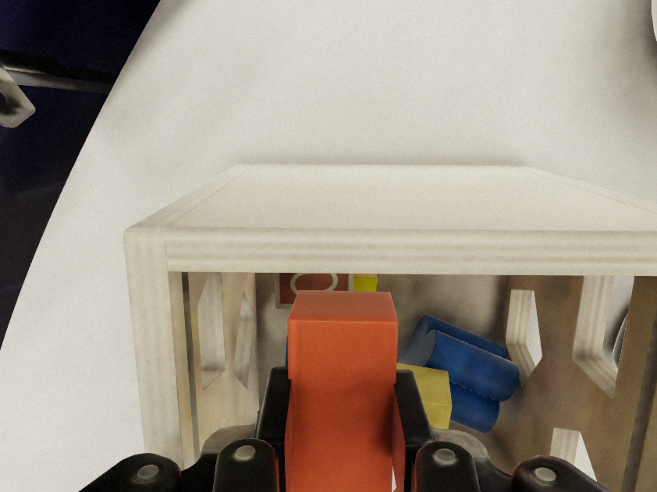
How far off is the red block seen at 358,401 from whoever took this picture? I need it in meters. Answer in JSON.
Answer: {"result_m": 0.141}
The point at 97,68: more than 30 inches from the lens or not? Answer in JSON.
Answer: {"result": true}
